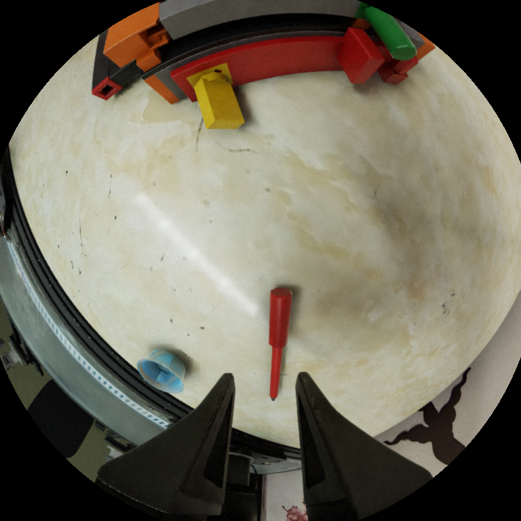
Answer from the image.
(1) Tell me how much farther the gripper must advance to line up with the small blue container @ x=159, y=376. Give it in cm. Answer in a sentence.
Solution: To be level with the small blue container @ x=159, y=376, the gripper must still advance 4.2 centimeters.
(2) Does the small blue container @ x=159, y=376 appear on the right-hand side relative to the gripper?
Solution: No
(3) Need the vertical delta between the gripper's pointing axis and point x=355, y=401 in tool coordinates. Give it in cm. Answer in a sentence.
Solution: The up/down offset of point x=355, y=401 from the tool axis, in the tool frame, is 12.5 centimeters down.
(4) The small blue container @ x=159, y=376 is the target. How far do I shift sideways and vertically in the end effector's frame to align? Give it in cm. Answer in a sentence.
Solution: Aligning the claw with the small blue container @ x=159, y=376 in the gripper's own frame takes 10.4 centimeters left and 6.8 centimeters down.
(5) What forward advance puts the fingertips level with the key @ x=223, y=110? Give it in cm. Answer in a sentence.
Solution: The approach-axis offset between the TCP and the key @ x=223, y=110 is 2.6 centimeters.
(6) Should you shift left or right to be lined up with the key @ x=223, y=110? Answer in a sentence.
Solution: To line up with the key @ x=223, y=110, the gripper must shift left.
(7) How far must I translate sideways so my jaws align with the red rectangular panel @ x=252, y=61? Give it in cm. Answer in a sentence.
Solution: The lateral offset of the red rectangular panel @ x=252, y=61 from the gripper fingertips is 0.7 centimeters left.
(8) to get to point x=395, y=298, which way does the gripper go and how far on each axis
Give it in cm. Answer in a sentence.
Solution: In gripper coordinates, the offset from the fingertips to point x=395, y=298 is 10.3 centimeters right, 2.2 centimeters up and 4.7 centimeters forward.
